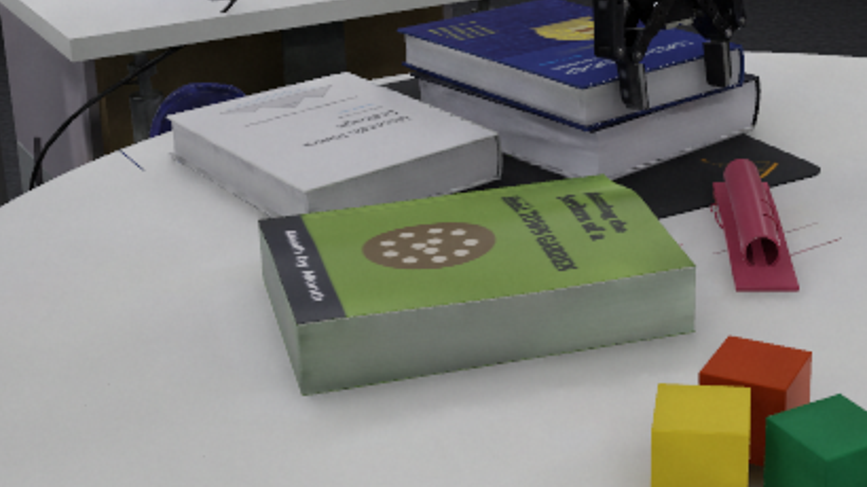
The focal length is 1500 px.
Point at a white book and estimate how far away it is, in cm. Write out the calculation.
Location: (294, 157)
Edges: (178, 162), (475, 123)
Size in pixels = √((475 - 178)² + (162 - 123)²) = 300 px
Real size ≈ 25.9 cm
Depth = focal length · real size / size in pixels = 1500 · 25.9 / 300 = 129.5 cm
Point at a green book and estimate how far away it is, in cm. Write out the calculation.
Location: (356, 274)
Edges: (273, 308), (686, 254)
Size in pixels = √((686 - 273)² + (308 - 254)²) = 417 px
Real size ≈ 26.5 cm
Depth = focal length · real size / size in pixels = 1500 · 26.5 / 417 = 95.3 cm
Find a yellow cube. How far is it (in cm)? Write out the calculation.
Location: (707, 460)
Edges: (651, 448), (748, 452)
Size in pixels = √((748 - 651)² + (452 - 448)²) = 97 px
Real size ≈ 4.9 cm
Depth = focal length · real size / size in pixels = 1500 · 4.9 / 97 = 75.8 cm
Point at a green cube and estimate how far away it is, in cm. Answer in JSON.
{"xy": [853, 479], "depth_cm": 74.5}
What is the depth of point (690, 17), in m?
1.216
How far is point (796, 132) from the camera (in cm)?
134.4
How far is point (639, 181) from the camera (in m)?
1.229
